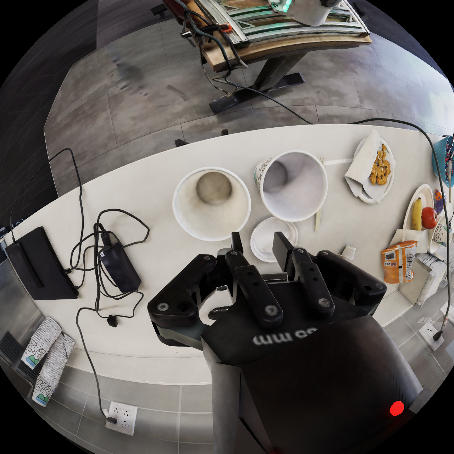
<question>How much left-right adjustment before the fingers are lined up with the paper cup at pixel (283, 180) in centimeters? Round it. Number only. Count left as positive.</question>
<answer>-8</answer>
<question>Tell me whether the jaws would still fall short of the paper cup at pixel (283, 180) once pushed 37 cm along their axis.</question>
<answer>No.</answer>
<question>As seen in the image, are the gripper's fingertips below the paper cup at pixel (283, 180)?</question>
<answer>Yes.</answer>
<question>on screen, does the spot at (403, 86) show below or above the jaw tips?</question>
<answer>Above.</answer>
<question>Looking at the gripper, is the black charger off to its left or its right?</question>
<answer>left</answer>
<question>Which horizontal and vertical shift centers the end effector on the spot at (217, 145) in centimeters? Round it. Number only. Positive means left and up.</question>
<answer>[4, 10]</answer>
